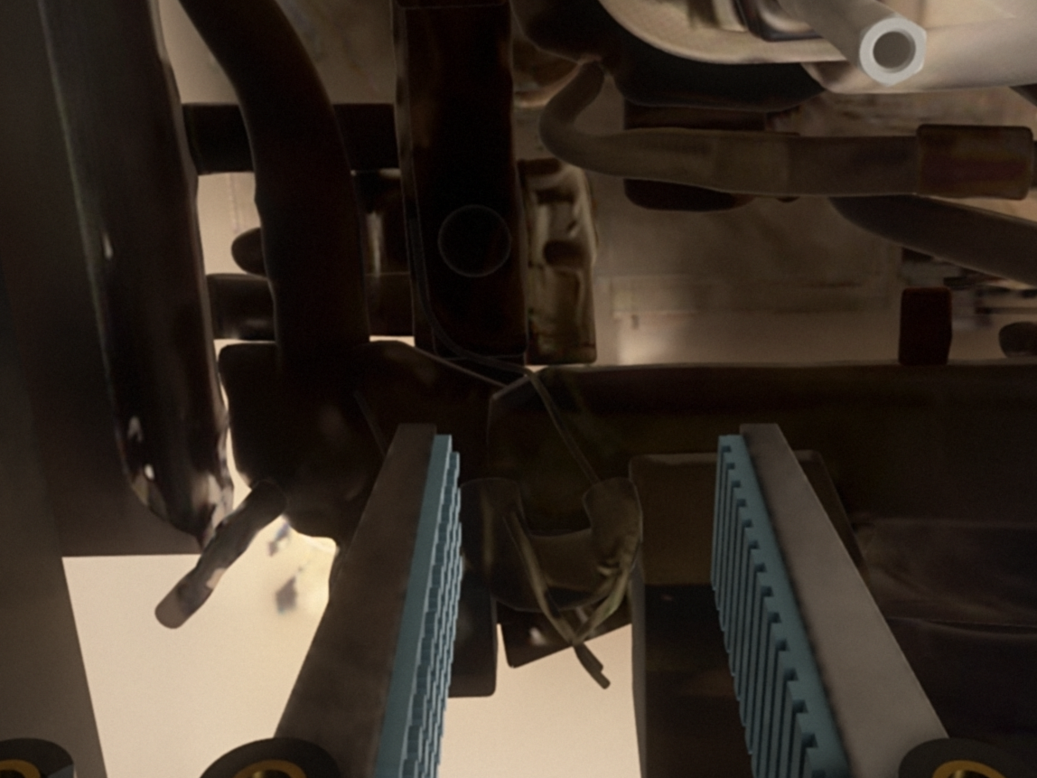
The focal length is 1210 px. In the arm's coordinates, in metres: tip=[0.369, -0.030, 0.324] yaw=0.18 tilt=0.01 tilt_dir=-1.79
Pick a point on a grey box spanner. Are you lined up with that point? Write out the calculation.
Grey box spanner: pixel (839, 17)
Where the gripper would land: (560, 22)
Offset right in the picture ≈ 0.050 m
Offset up in the picture ≈ 0.050 m
Picture right, in the arm's axes = (cos(yaw), sin(yaw)) = (cos(0.18), sin(0.18)) = (0.984, 0.179)
Picture up, in the arm's axes = (-sin(yaw), cos(yaw)) = (-0.179, 0.984)
Move = offset right × picture right + offset up × picture up = 0.050 × (0.984, 0.179) + 0.050 × (-0.179, 0.984) = (0.040, 0.058) m
Target = tip + move = (0.369, -0.030) + (0.040, 0.058) = (0.409, 0.028) m
Distance to move = √(0.040² + 0.058²) = 0.070 m
Lined up (within 0.02 m)? 0.070 ≥ 0.02, so no
